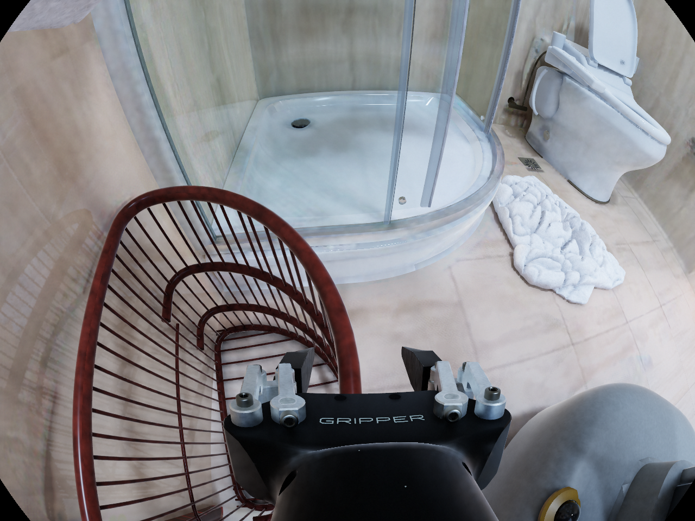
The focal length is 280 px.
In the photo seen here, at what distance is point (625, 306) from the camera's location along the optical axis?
1.979ft

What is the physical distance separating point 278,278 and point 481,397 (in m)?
0.348

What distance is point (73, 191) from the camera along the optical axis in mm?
199

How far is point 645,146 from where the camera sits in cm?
53.4

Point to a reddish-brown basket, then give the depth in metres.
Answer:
[336,324], 0.200 metres

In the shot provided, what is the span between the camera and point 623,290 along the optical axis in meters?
0.640

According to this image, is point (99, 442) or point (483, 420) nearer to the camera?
point (483, 420)

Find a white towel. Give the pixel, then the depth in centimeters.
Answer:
(557, 240), 69.1 centimeters

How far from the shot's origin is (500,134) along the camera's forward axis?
118.0 centimetres

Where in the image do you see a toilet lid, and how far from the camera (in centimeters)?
[593,56], 58.6 centimeters

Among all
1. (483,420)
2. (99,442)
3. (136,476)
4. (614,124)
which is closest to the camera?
(483,420)

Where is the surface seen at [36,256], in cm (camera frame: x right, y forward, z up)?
(-29.2, 14.9, 0.3)

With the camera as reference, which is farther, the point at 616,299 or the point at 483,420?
the point at 616,299

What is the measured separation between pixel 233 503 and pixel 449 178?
3.296 ft

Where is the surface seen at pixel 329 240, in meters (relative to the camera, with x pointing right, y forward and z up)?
(-0.034, 0.549, 0.040)

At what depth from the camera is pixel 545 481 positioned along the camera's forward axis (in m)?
0.221

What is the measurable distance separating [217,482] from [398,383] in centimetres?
43.1

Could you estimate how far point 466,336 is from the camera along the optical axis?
1.938 ft

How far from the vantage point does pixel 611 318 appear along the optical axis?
58.5cm

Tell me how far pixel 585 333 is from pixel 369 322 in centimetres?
61.4
